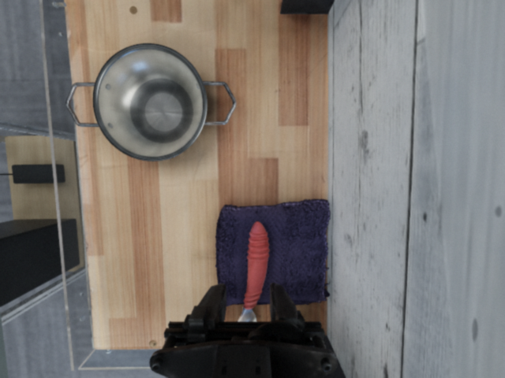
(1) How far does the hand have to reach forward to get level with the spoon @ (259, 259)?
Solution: 20 millimetres
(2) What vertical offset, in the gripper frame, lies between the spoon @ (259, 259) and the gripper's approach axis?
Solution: up by 22 millimetres
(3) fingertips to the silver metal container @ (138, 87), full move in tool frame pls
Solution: left by 104 millimetres, up by 182 millimetres and forward by 45 millimetres
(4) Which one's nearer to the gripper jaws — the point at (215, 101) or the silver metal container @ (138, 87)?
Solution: the point at (215, 101)
